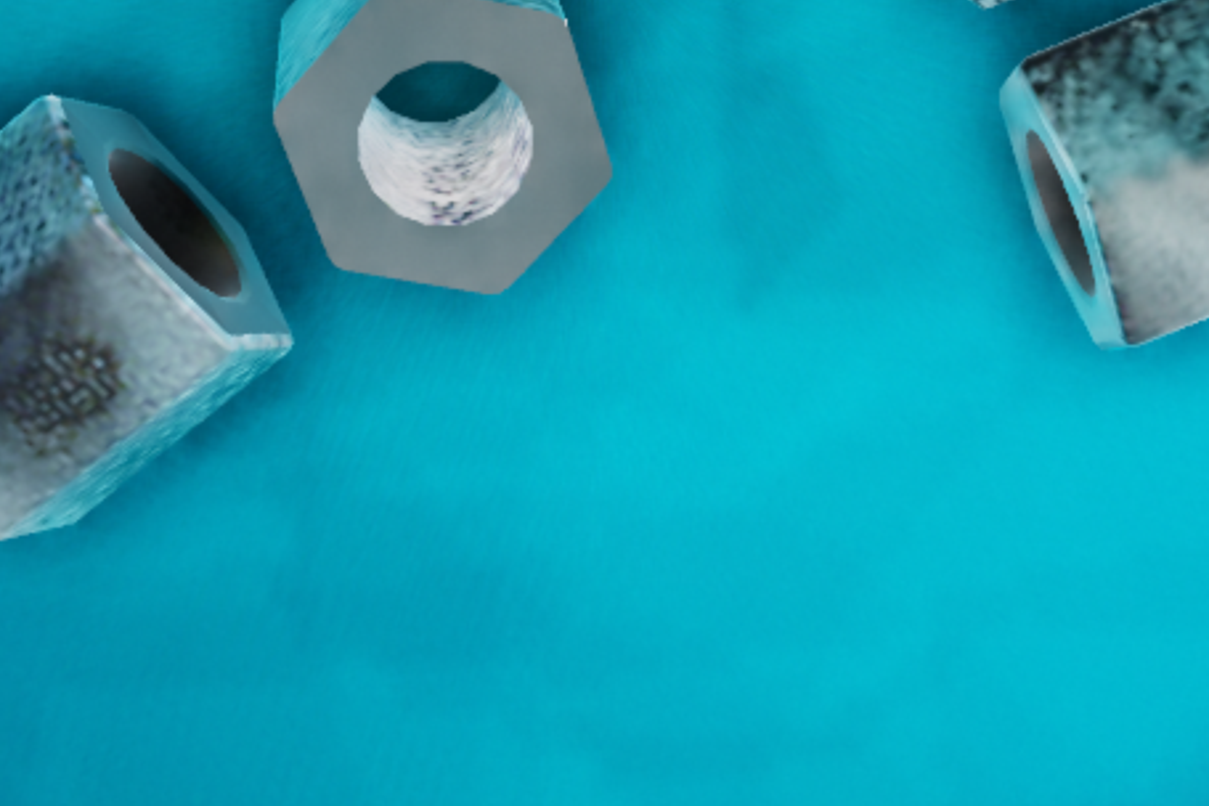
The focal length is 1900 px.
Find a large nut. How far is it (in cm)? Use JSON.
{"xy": [110, 338], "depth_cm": 11.2}
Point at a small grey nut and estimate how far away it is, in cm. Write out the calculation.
Location: (531, 136)
Opposite edges: (278, 132), (601, 132)
Apparent span = 601 - 278 = 323 px
True span ≈ 1.8 cm
Depth = focal length * true span / apparent span = 1900 * 1.8 / 323 = 10.6 cm
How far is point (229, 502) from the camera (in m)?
0.139
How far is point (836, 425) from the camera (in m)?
0.143
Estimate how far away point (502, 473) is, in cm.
14.1
